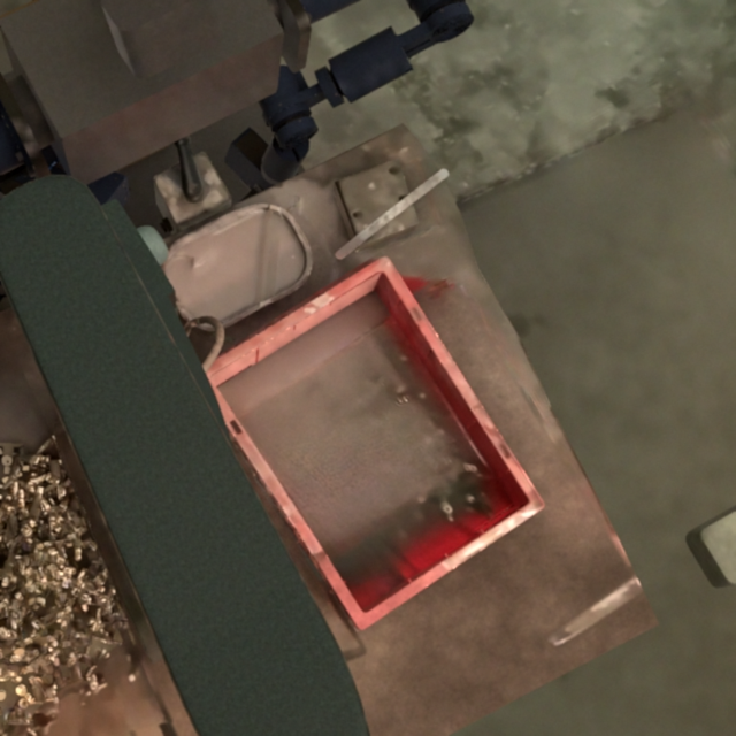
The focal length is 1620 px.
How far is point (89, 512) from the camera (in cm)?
206.3
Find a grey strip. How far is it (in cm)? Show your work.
Location: (414, 197)
Endpoints: (336, 257), (447, 170)
Span in the image = √((447 − 336)² + (257 − 170)²) = 141 px
True span ≈ 20.5 cm
Distance from the camera = focal length × true span ÷ span in the image = 1620 × 20.5 ÷ 141 = 235.5 cm
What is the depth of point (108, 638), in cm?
215.8
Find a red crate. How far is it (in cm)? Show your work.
Location: (368, 504)
Endpoints: (286, 312), (450, 570)
Span in the image = √((450 − 286)² + (570 − 312)²) = 306 px
True span ≈ 40.5 cm
Distance from the camera = focal length × true span ÷ span in the image = 1620 × 40.5 ÷ 306 = 214.4 cm
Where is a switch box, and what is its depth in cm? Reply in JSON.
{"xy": [169, 197], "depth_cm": 226.8}
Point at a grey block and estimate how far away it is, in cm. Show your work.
Location: (374, 183)
Endpoints: (340, 211), (406, 186)
Span in the image = √((406 − 340)² + (211 − 186)²) = 71 px
True span ≈ 10.0 cm
Distance from the camera = focal length × true span ÷ span in the image = 1620 × 10.0 ÷ 71 = 228.2 cm
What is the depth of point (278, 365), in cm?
223.0
